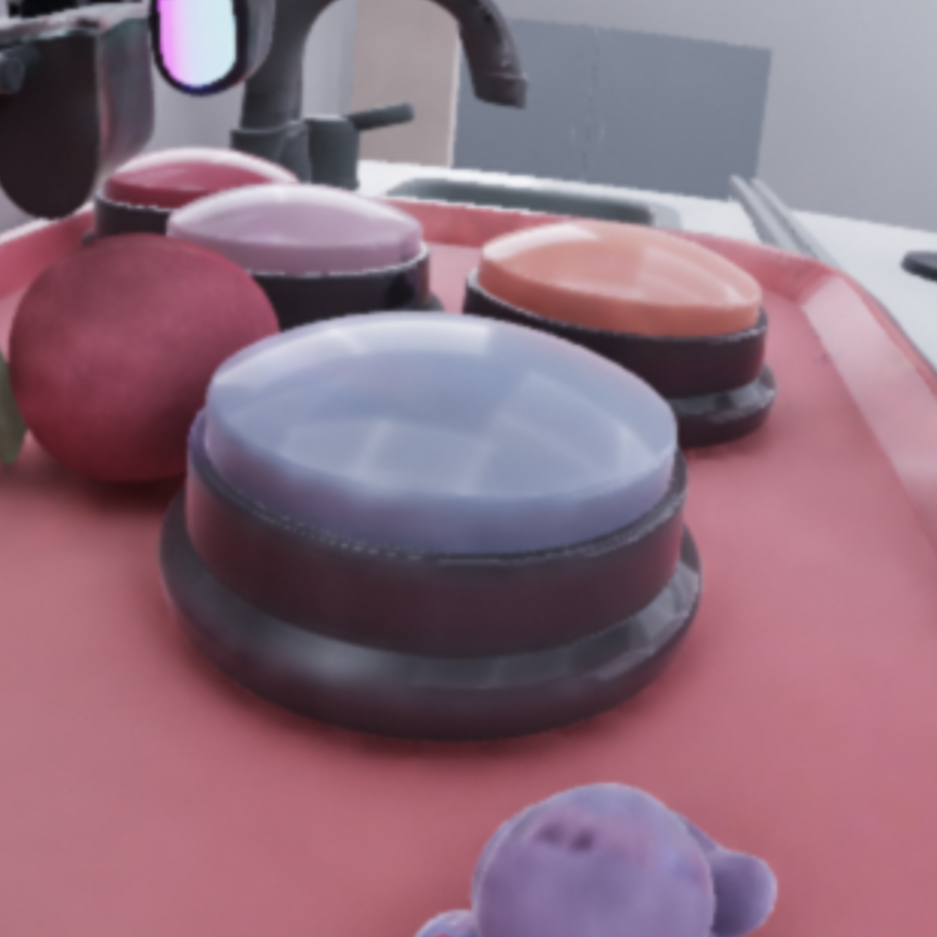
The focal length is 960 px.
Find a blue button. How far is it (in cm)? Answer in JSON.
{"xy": [391, 566], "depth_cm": 11.3}
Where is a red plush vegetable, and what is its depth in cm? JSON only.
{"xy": [128, 355], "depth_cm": 15.6}
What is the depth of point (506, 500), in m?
0.115
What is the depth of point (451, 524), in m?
0.114
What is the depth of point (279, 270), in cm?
23.2
